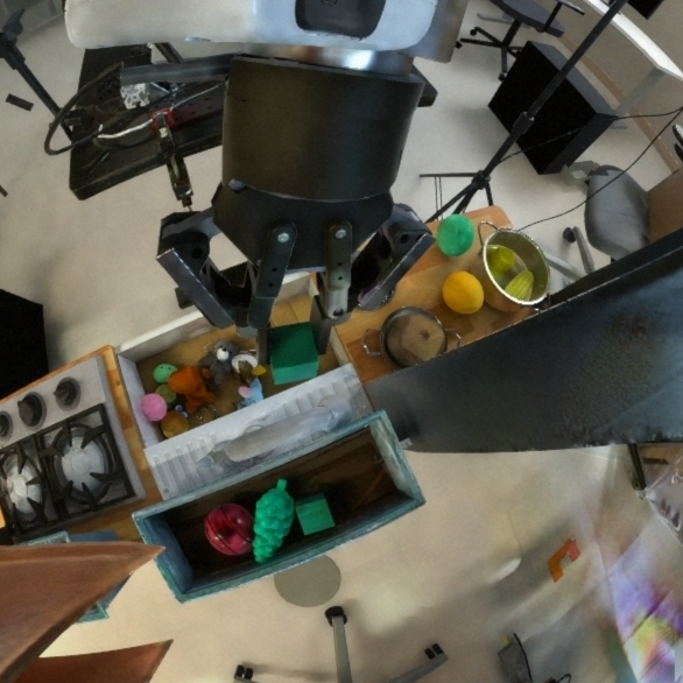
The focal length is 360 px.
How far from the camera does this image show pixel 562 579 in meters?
0.99

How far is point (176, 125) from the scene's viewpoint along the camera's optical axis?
400 mm

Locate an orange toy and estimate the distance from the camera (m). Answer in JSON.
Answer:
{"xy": [192, 381], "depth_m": 0.503}

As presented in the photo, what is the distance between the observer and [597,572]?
1.01 meters

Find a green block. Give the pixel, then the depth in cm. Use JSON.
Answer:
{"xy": [284, 359], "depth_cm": 21.7}

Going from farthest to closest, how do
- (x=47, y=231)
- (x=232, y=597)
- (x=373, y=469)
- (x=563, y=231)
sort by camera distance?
(x=563, y=231) > (x=47, y=231) > (x=232, y=597) > (x=373, y=469)

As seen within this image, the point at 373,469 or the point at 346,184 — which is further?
the point at 373,469

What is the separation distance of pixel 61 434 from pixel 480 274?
679mm

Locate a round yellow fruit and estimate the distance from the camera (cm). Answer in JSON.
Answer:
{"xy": [470, 297], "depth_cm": 48.7}

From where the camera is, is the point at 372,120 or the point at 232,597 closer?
the point at 372,120

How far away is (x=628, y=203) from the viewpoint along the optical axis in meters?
0.80

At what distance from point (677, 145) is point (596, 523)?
1.43 metres

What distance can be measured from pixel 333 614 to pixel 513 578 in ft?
2.14

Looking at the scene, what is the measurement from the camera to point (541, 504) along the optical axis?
1059 mm

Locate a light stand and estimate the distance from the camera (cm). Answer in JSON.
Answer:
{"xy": [522, 126], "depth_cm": 63.5}

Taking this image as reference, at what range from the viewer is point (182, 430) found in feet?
1.66

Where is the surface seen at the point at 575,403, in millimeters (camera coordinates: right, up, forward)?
(104, -28, 134)

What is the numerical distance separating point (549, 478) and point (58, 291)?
1.91m

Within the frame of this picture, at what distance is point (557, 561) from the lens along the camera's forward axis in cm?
100.8

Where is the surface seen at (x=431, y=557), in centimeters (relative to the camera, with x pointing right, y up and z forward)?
(28.4, -69.3, 97.4)

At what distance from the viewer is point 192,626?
817 millimetres
